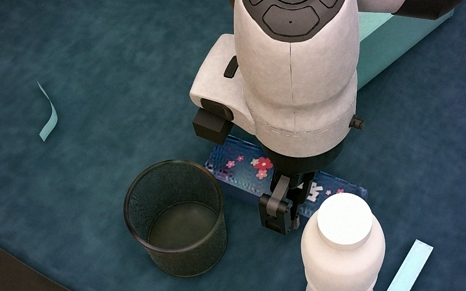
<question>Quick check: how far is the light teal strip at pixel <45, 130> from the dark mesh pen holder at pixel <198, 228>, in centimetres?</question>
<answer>About 20.1 centimetres, straight-line.</answer>
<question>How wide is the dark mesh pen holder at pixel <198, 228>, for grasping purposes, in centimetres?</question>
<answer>Around 8.8 centimetres across.</answer>
